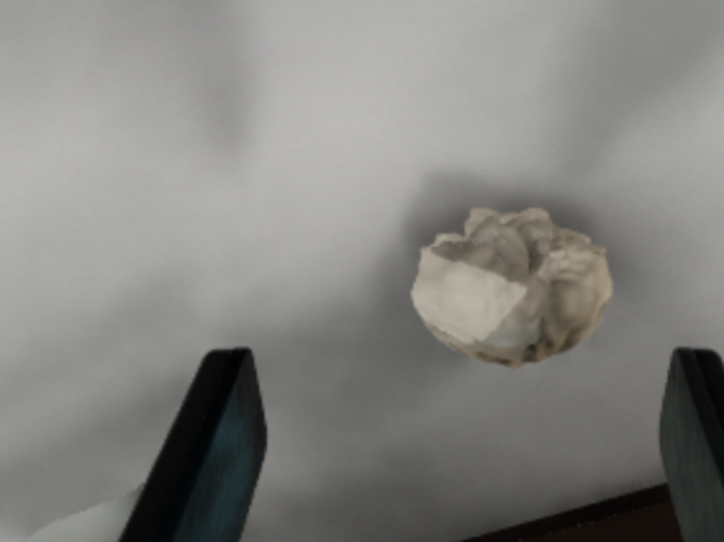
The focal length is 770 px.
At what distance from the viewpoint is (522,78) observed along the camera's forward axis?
134 millimetres

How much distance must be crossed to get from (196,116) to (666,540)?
203 mm

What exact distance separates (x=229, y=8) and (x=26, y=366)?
0.147 m

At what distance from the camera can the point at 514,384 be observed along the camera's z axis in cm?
22.8

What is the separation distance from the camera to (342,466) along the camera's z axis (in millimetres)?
284

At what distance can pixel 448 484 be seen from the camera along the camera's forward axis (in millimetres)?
291

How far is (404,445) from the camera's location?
0.875 feet

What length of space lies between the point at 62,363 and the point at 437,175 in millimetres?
132

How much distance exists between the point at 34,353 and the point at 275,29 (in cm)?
14.0

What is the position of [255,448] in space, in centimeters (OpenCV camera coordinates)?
(-1.5, 2.6, 13.0)

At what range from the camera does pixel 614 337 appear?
0.666 feet

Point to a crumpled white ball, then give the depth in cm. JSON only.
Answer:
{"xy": [527, 271], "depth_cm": 15.1}

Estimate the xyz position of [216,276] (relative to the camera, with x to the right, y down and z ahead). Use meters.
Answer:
(-0.033, 0.000, 0.196)

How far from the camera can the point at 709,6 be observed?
11.7 centimetres

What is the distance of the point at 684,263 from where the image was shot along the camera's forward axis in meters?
0.174
